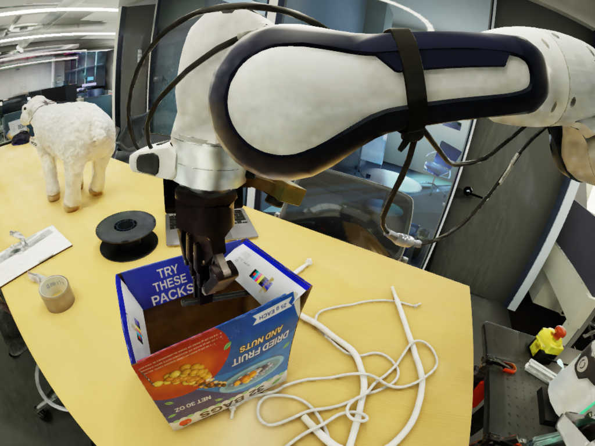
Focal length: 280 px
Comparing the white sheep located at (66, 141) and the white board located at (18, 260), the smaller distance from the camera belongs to the white board.
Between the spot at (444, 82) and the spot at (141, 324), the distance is 17.2 inches.
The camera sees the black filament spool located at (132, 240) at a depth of 27.5 inches.
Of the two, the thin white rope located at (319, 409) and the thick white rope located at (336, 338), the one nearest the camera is the thin white rope.
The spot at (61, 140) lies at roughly 28.4 inches from the camera.
